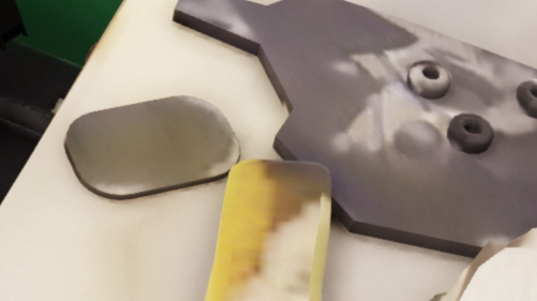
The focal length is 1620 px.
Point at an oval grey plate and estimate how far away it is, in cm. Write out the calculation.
Pixel: (183, 141)
Opposite edges: (69, 163), (233, 131)
Apparent size = sqrt((233 - 69)^2 + (163 - 131)^2) = 167 px
Actual size ≈ 5.4 cm
Depth = focal length * actual size / apparent size = 1620 * 5.4 / 167 = 52.4 cm
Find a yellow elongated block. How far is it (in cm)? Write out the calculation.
Pixel: (271, 239)
Opposite edges: (205, 288), (321, 292)
Apparent size = sqrt((321 - 205)^2 + (292 - 288)^2) = 116 px
Actual size ≈ 3.2 cm
Depth = focal length * actual size / apparent size = 1620 * 3.2 / 116 = 44.7 cm
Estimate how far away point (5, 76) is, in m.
1.208
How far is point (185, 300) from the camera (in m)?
0.464
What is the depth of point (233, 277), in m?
0.450
